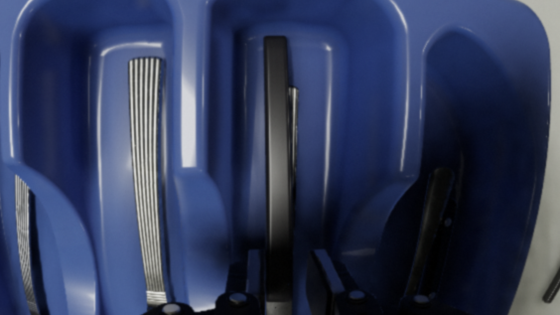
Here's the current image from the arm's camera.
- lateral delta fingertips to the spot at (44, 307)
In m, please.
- Should be 0.137 m to the left.
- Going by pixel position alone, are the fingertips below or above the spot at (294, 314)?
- In the image, the fingertips are above the spot at (294, 314).
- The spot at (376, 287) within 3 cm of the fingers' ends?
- no
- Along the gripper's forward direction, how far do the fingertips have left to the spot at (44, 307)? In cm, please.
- Looks like 1.6 cm.
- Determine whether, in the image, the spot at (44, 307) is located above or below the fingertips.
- The spot at (44, 307) appears below the fingertips in the image.
